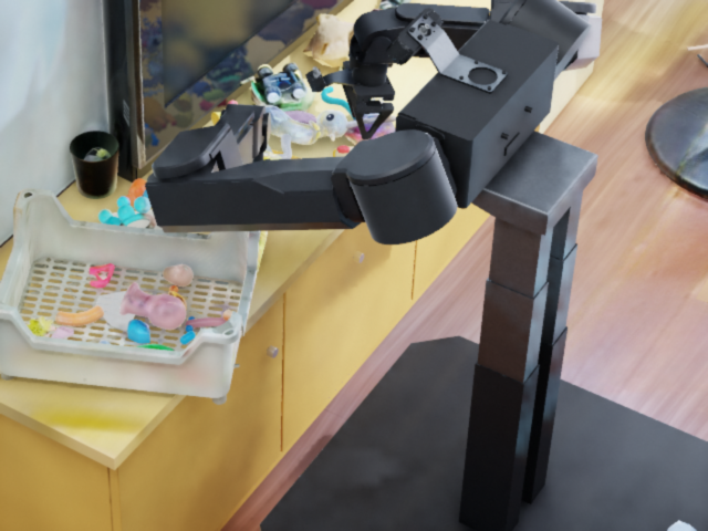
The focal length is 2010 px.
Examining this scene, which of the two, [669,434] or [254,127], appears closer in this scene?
[254,127]

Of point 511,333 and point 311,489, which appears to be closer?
point 511,333

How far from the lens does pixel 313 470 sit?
10.619 ft

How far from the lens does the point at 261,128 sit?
3.095m

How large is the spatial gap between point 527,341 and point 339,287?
2.219 feet

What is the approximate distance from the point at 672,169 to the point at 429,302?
2.161ft

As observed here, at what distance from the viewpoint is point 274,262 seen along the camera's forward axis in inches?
127.30

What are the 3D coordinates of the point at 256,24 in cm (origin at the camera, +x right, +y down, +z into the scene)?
(-17.0, -41.7, 348.8)

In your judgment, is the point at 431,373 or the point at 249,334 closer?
the point at 249,334

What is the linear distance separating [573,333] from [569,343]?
0.098 ft

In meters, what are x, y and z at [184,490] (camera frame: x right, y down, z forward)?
(-0.270, 0.359, 3.206)

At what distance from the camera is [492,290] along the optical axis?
2828 millimetres

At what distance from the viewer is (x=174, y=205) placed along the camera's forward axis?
279.1 cm

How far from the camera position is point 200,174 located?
109.31 inches

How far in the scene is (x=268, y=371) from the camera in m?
3.328

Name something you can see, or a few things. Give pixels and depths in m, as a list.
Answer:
- black cup (99,184): 3.308 m
- cream plastic basket (215,356): 2.921 m

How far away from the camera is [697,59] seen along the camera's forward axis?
4534 millimetres

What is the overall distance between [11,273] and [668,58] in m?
1.997
